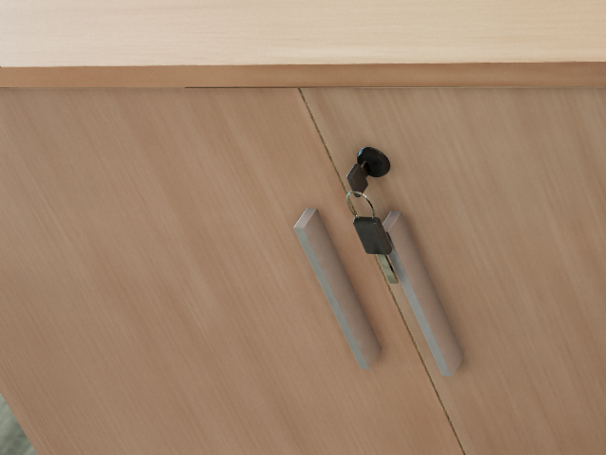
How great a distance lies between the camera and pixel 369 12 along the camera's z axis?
137.0 cm

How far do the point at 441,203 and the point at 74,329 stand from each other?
41.4cm

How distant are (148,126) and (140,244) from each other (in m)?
0.13

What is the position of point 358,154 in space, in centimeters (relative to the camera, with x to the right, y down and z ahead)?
(3.5, -4.6, 138.3)

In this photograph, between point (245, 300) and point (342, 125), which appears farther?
point (245, 300)

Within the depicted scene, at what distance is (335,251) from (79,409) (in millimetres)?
385

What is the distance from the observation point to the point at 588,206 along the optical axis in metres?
1.32

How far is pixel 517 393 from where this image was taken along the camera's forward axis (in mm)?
1479

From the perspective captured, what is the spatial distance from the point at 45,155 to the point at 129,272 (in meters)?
0.11

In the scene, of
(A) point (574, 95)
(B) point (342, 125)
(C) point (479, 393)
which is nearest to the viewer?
(A) point (574, 95)

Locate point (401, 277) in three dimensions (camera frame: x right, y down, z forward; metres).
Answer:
(0.064, 0.032, 1.419)

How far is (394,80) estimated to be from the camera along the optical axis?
4.336 ft

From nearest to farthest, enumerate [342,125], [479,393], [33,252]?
[342,125]
[479,393]
[33,252]

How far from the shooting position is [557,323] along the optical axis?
140.9 cm

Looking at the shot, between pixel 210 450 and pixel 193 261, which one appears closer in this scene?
pixel 193 261

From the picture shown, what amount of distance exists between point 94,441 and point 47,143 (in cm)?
34.2

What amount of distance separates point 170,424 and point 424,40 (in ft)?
1.67

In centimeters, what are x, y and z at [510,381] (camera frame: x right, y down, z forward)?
(14.1, 10.4, 147.3)

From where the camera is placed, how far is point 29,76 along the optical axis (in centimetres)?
149.0

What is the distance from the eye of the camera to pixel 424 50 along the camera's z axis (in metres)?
1.31

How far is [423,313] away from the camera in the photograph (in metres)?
1.43

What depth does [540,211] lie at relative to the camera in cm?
134.5

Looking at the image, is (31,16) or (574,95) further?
(31,16)
